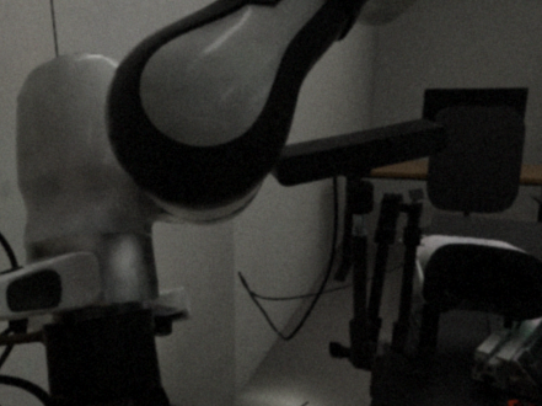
Pixel <145, 4> appears at a camera distance of 1.07 metres.
Depth comparison of pixel <10, 175> and pixel <267, 348>: the farther is pixel <267, 348>.
The virtual reality headset at <476, 284> is at a depth of 0.66 metres.
Measured from the camera, pixel <227, 366> is 1.68 metres away.
The Euclidean distance from pixel <227, 366> to pixel <145, 4> measures 1.21 metres.
Relative to the camera, pixel <272, 362> sits at a depth of 2.07 metres.
Between the virtual reality headset at <476, 284> and pixel <272, 362>, the distance is 1.55 metres.
